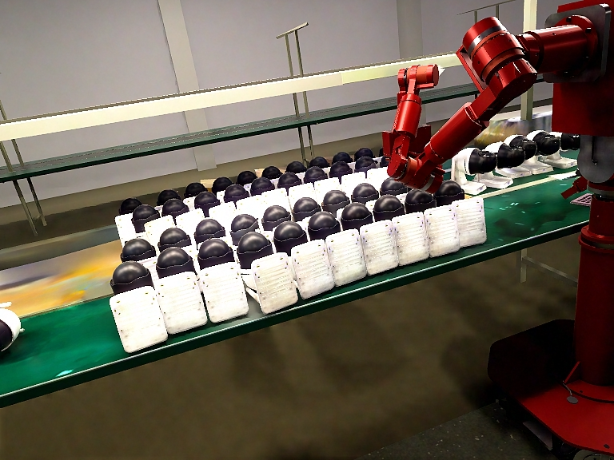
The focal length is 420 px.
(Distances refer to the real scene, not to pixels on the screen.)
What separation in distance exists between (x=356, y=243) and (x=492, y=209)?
0.640 m

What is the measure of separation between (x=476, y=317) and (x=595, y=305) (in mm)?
937

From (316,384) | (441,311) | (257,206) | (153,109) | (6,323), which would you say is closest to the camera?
(6,323)

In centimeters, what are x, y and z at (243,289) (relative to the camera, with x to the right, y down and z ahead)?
(-15.3, 14.3, 102.3)

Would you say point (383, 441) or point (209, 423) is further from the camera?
point (209, 423)

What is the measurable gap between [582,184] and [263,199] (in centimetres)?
103.8

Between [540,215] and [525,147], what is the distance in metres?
0.446

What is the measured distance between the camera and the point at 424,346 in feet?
6.463

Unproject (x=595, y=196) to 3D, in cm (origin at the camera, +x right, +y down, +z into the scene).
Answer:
(80.1, -9.4, 118.1)

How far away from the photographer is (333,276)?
1.090 m

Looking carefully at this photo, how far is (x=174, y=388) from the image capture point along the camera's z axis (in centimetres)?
194.8

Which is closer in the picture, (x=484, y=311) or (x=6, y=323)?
(x=6, y=323)

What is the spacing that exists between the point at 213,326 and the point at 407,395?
3.360 feet

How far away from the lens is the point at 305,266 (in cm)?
105.2

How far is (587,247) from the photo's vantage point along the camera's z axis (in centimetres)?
118.2

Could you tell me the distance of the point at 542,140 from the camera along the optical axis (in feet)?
5.643

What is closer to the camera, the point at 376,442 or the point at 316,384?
the point at 376,442

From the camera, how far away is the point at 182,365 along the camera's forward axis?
6.902 feet

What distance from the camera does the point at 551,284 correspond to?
2309 mm

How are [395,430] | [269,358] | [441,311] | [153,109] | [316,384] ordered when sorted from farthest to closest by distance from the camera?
[441,311] → [269,358] → [316,384] → [395,430] → [153,109]

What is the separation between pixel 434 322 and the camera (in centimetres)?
214.0

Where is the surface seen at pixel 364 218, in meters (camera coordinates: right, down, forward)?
(0.161, -0.033, 1.195)

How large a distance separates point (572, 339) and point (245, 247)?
1242mm
